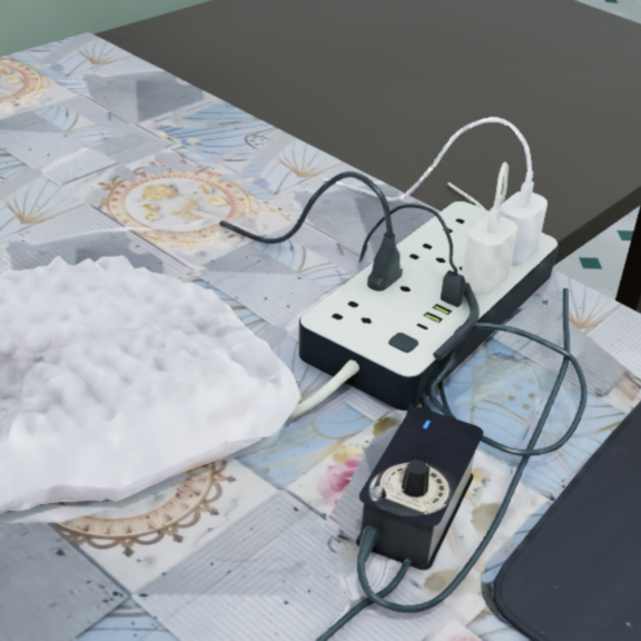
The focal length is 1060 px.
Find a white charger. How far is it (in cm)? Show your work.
Pixel: (480, 252)
Edge pixels: (480, 293), (499, 197)
Apparent size = √((499 - 480)² + (293 - 197)²) = 98 px
Physical size ≈ 7.3 cm
Depth = focal length × physical size / apparent size = 1060 × 7.3 / 98 = 79.0 cm
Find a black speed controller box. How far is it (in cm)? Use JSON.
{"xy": [412, 466], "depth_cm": 59.5}
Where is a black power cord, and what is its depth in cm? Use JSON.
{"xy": [581, 405], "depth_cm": 69.9}
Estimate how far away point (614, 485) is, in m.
0.672
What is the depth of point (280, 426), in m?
0.670
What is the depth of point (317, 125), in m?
1.044
